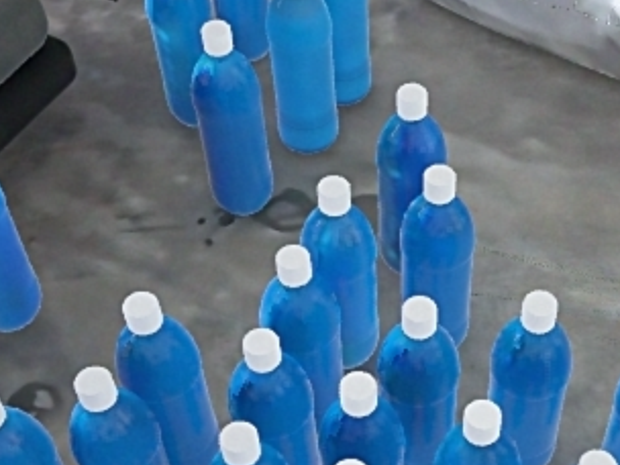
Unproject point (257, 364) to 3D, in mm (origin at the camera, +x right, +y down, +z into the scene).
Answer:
(-44, 112, 968)

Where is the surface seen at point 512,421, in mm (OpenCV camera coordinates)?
(193, 180, 1062)

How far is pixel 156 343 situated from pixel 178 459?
0.170 metres

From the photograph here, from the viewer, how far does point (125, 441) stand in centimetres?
98.1

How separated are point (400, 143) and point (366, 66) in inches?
13.92

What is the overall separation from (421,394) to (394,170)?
281 millimetres

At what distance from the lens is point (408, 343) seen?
999 mm

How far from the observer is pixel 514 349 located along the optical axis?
1.003m

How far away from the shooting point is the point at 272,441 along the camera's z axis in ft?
3.357

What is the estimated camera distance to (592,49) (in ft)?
5.009

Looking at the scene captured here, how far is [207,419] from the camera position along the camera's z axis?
1.121 meters

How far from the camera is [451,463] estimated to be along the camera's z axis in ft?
3.075

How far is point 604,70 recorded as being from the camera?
1.549 m

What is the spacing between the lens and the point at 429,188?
108.1cm

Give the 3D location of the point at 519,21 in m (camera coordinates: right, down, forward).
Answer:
(0.287, -0.289, 1.566)
